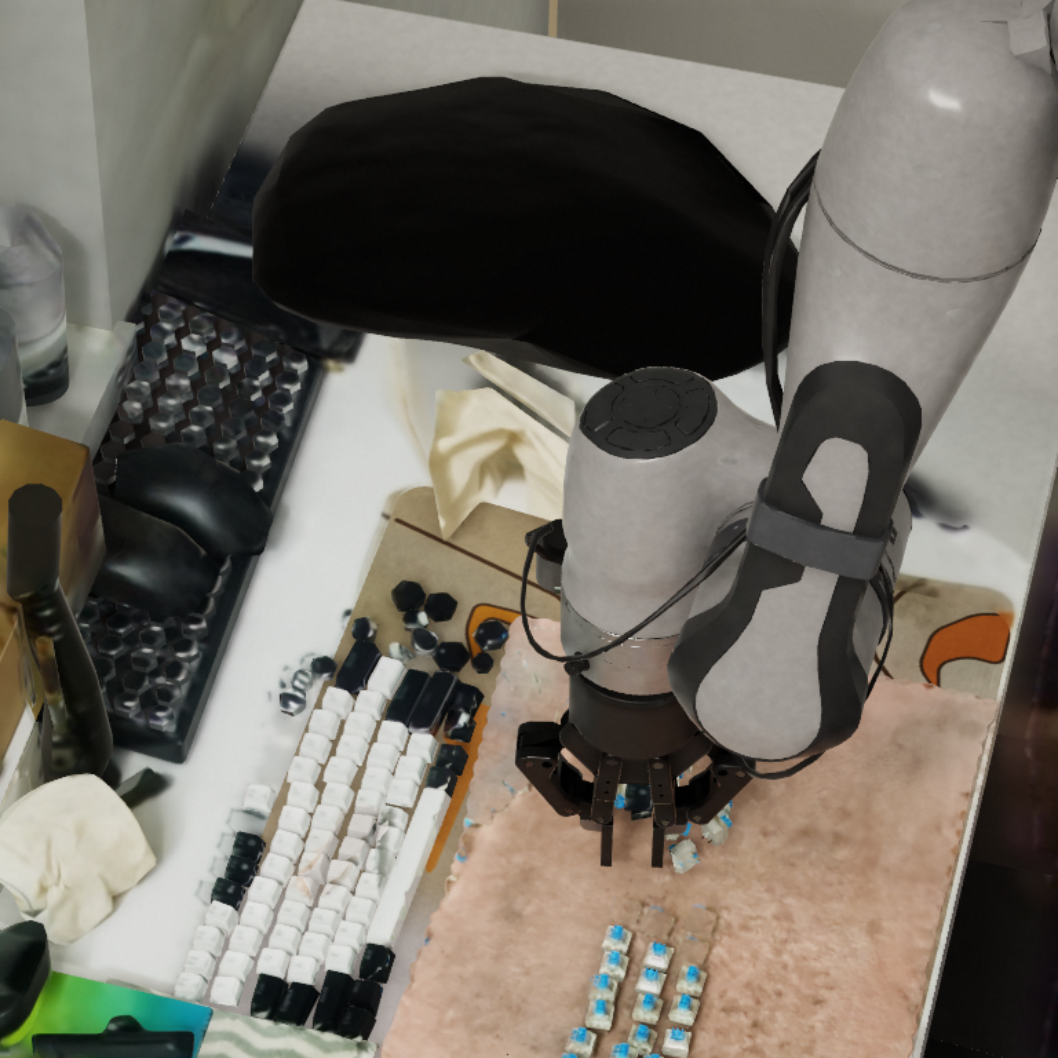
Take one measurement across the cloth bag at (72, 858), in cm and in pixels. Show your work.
Physical size: about 9.0 cm
Opposite edges: (27, 793), (112, 915)
Size in pixels = sqrt((112 - 27)^2 + (915 - 793)^2) = 149 px
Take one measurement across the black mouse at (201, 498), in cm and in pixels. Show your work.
Physical size: about 10.4 cm
Opposite edges: (121, 452), (267, 537)
Size in pixels = sqrt((267 - 121)^2 + (537 - 452)^2) = 169 px
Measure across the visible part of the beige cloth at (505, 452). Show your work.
Physical size: about 8.8 cm
Opposite edges: (428, 467), (565, 441)
Size in pixels = sqrt((565 - 428)^2 + (467 - 441)^2) = 139 px
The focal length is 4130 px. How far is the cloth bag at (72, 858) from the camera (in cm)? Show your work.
Distance = focal length * physical size / size in pixels = 4130 * 9.0 / 149 = 249.5 cm
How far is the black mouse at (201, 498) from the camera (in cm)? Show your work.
Distance = focal length * physical size / size in pixels = 4130 * 10.4 / 169 = 254.2 cm
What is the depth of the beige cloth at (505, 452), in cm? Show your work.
Distance = focal length * physical size / size in pixels = 4130 * 8.8 / 139 = 261.5 cm
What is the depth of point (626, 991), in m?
2.330
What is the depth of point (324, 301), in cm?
251.5
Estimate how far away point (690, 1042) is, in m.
2.307
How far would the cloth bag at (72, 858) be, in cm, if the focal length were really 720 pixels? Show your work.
Distance = focal length * physical size / size in pixels = 720 * 9.0 / 149 = 43.5 cm
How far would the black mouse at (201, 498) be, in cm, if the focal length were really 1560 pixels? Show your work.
Distance = focal length * physical size / size in pixels = 1560 * 10.4 / 169 = 96.0 cm
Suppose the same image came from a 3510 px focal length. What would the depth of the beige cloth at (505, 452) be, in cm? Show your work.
Distance = focal length * physical size / size in pixels = 3510 * 8.8 / 139 = 222.2 cm
